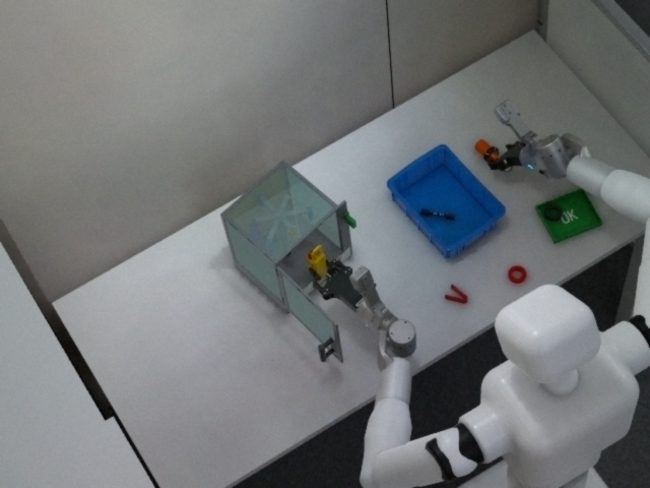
Camera-to-cabinet @ (299, 224) range?
Answer:
10.0 feet
The tray @ (580, 203) — depth?
Answer:
10.8 feet
I want the one farther from the camera, pixel (642, 208) or the blue box @ (428, 174).
Answer:
the blue box @ (428, 174)
Tell me the distance between the camera and pixel (139, 141).
Answer:
9.8 feet
Compute the depth of pixel (258, 16) in camera coordinates.
Answer:
9.5 feet
Distance between the tray @ (580, 203) and the blue box @ (428, 174) please
Answer:
1.2 feet
